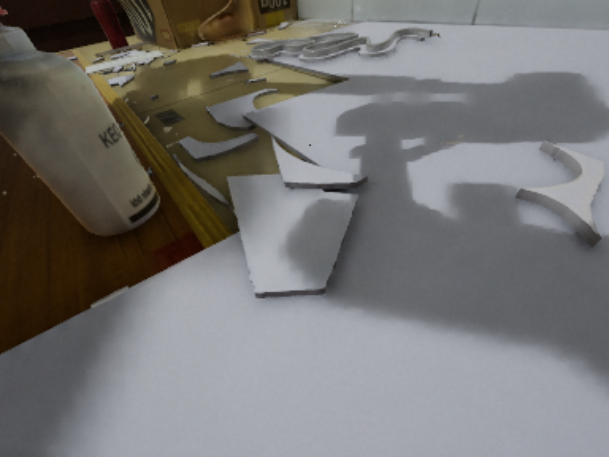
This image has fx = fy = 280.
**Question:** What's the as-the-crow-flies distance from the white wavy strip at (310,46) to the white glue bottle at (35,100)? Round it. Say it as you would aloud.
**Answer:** forty-three centimetres

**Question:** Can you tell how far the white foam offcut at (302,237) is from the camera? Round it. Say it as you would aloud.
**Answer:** fifteen centimetres

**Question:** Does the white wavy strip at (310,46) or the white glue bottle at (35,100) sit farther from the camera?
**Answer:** the white wavy strip

